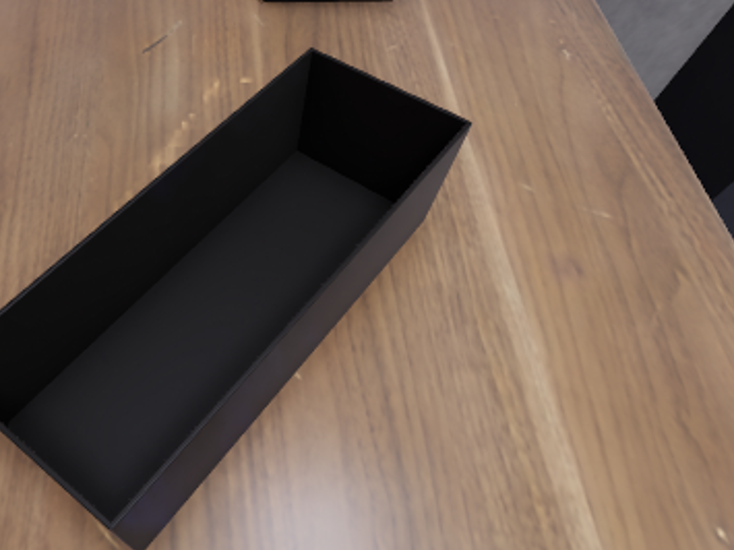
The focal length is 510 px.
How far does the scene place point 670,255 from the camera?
0.965ft

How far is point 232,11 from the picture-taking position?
0.35m

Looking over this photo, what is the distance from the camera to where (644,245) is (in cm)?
29.5

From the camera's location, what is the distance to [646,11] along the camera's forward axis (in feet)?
3.76

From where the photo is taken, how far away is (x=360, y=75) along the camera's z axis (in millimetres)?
244

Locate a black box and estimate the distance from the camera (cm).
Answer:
(87,364), 18.2 cm

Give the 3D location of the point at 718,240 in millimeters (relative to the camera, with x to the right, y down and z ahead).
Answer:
(151, -5, 306)

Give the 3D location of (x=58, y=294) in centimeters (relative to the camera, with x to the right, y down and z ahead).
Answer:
(-10.8, 0.6, 15.7)

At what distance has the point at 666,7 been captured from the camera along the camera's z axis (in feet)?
3.78

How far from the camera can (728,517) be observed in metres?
0.21

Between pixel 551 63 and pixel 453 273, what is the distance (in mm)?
174

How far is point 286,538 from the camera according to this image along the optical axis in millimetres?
164
